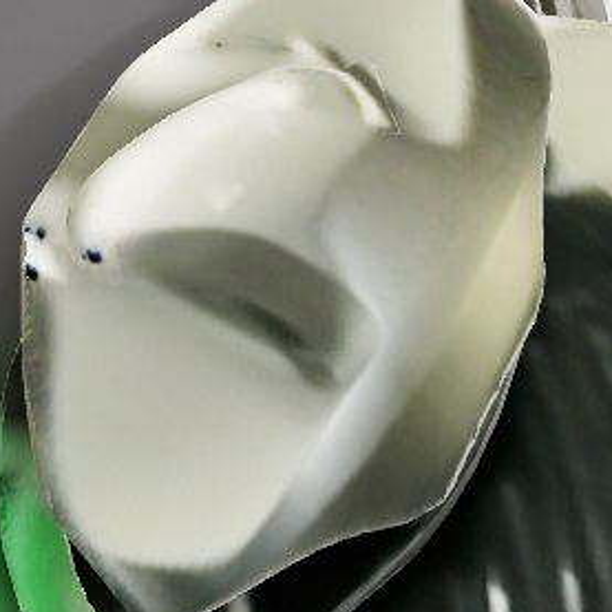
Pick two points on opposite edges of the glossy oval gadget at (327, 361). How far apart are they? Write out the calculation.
Physical size ≈ 8.4 cm
Edges: (16, 350), (514, 368)
Size in pixels = √((514 - 16)² + (368 - 350)²) = 498 px
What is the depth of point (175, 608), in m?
0.373
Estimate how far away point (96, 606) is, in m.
0.412
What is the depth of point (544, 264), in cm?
44.5
